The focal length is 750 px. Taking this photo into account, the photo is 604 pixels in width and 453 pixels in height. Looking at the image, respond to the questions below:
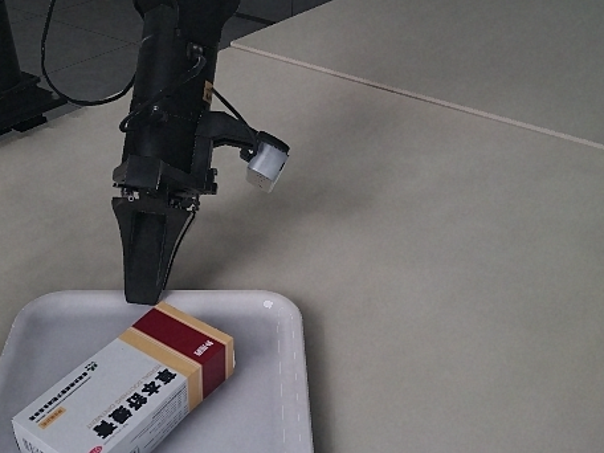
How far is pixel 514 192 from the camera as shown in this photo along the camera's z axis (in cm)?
72.7

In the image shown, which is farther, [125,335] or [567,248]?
[567,248]

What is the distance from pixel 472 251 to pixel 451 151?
0.187 metres

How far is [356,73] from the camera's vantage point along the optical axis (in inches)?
37.79

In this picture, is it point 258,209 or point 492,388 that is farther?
point 258,209

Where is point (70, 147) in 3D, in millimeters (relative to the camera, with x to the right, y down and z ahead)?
(-236, -81, 772)

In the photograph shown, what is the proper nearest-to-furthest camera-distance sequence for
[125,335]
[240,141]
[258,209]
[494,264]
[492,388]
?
[125,335], [492,388], [240,141], [494,264], [258,209]

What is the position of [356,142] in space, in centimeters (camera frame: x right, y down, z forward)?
(5.9, -9.0, 80.7)

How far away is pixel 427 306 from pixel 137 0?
0.319 metres

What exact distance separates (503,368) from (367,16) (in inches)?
30.44

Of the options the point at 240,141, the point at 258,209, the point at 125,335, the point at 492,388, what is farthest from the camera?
the point at 258,209

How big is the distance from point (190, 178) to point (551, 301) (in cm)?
29.2

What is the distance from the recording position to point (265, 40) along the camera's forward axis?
3.459 feet

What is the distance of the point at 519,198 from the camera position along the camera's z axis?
2.357 feet

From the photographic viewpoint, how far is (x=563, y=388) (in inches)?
19.80

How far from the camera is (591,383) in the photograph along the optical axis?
508 mm

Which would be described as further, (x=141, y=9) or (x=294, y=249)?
(x=294, y=249)

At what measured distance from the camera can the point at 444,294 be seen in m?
0.586

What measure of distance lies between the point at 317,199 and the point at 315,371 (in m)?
0.230

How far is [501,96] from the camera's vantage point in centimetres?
91.5

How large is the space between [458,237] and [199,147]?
250mm

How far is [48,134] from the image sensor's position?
79.5 cm

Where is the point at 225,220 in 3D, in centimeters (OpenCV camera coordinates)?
(-6.7, -0.5, 66.5)
